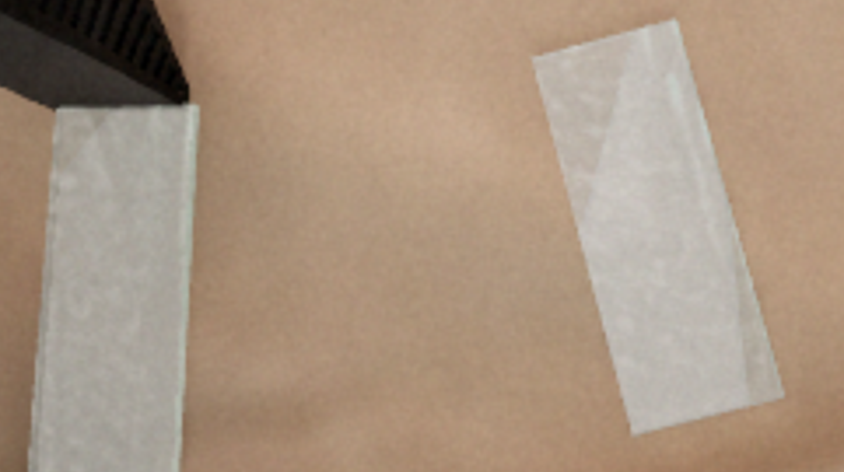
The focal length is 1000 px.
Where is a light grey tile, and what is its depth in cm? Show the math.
Location: (110, 190)
Edge pixels: (38, 313), (189, 321)
Size in the image = √((189 - 38)² + (321 - 313)²) = 151 px
True size ≈ 2.9 cm
Depth = focal length × true size / size in the image = 1000 × 2.9 / 151 = 19.2 cm
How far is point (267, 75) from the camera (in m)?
0.194
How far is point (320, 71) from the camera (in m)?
0.193
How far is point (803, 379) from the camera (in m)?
0.177
